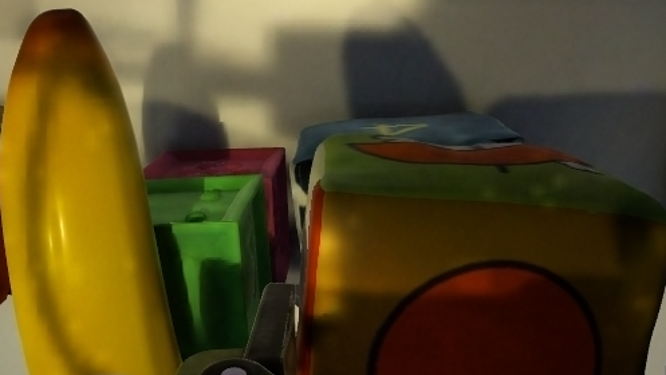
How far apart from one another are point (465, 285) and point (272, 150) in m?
0.165

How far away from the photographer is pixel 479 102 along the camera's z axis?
0.288 m

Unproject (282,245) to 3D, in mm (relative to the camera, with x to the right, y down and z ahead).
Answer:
(-23, 26, 299)

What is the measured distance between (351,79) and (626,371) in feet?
0.565

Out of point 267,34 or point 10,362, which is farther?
point 10,362

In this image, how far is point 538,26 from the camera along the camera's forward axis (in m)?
0.279

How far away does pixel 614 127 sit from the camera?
0.290 m

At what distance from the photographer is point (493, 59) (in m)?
0.283

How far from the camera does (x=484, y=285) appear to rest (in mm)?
139

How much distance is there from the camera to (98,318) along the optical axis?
0.161m

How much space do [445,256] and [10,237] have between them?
103 mm

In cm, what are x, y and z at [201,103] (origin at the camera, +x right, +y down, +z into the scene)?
(-5.6, -3.6, 29.0)

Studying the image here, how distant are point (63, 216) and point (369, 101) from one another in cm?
15.9

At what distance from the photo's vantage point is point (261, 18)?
280 mm

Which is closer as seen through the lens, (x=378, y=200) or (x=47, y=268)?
(x=378, y=200)

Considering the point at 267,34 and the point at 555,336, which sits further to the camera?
the point at 267,34

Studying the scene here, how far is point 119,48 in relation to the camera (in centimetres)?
28.5
